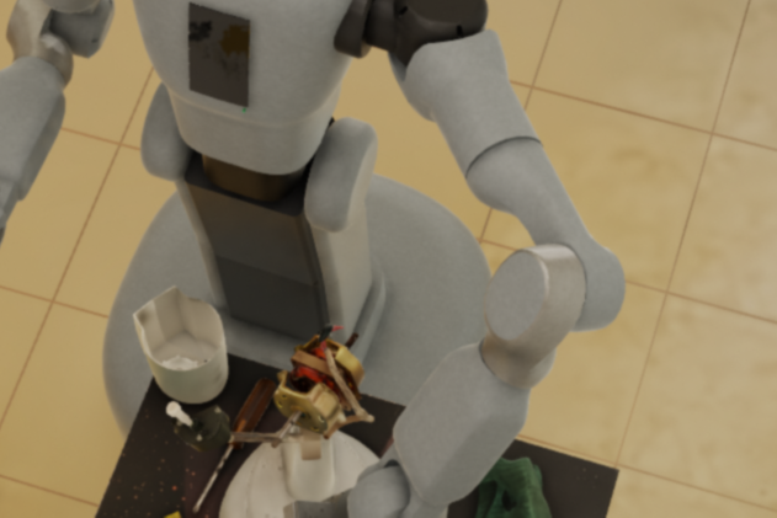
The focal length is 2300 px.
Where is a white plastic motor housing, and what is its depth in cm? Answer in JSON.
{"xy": [166, 337], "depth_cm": 287.8}
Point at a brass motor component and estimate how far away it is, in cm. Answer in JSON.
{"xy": [341, 356], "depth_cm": 251.2}
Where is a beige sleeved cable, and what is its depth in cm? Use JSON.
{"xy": [358, 416], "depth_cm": 250.2}
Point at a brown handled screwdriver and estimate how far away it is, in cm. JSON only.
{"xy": [260, 393], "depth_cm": 283.7}
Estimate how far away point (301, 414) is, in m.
2.514
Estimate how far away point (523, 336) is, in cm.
226.1
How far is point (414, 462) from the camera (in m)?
2.422
